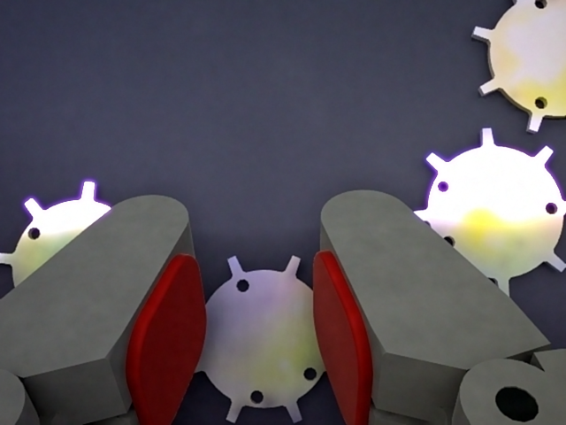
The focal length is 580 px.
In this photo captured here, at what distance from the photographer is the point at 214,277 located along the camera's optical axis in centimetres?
15.3

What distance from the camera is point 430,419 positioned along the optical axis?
100mm

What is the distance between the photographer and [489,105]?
0.515 feet

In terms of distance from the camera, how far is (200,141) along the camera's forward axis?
0.520 ft

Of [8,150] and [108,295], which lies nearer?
[108,295]

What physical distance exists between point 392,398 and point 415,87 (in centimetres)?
9.0

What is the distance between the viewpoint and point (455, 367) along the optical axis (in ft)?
0.30

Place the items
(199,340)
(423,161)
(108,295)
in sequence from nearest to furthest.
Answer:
1. (108,295)
2. (199,340)
3. (423,161)

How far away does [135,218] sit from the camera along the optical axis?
123mm

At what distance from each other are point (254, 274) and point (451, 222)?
2.09 inches

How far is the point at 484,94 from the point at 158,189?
92mm

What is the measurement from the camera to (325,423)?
0.482ft

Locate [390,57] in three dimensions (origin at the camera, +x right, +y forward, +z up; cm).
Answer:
(3.0, 16.0, 4.3)

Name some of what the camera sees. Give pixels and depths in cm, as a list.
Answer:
- toothed plate (498, 223): 15.0 cm

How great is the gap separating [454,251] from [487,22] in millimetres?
81

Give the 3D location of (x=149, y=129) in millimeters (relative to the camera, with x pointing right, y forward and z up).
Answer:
(-37, 159, 23)

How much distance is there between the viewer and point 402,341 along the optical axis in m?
0.10

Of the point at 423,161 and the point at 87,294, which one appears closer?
the point at 87,294
